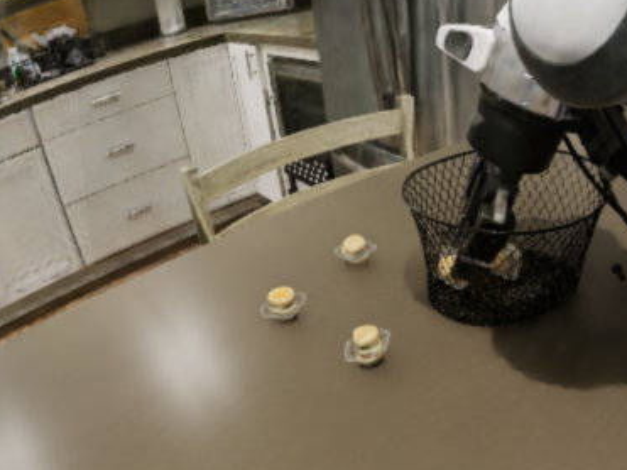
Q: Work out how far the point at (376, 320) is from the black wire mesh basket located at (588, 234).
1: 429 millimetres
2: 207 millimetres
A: 2: 207 millimetres
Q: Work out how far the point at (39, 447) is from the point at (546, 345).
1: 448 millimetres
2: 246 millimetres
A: 1: 448 millimetres
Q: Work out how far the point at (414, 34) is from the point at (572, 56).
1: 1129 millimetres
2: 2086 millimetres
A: 1: 1129 millimetres
